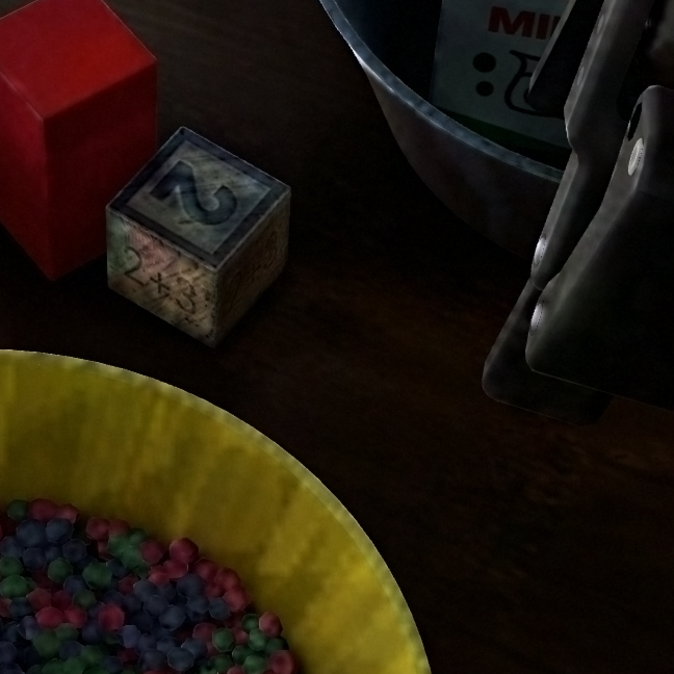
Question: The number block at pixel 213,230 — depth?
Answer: 63.3 cm

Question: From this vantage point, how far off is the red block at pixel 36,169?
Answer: 63.0 cm

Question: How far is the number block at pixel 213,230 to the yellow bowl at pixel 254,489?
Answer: 9.0 cm

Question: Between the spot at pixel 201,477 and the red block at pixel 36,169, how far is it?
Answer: 9.8 cm

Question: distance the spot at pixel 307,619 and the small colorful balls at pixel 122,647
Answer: 3.8 cm

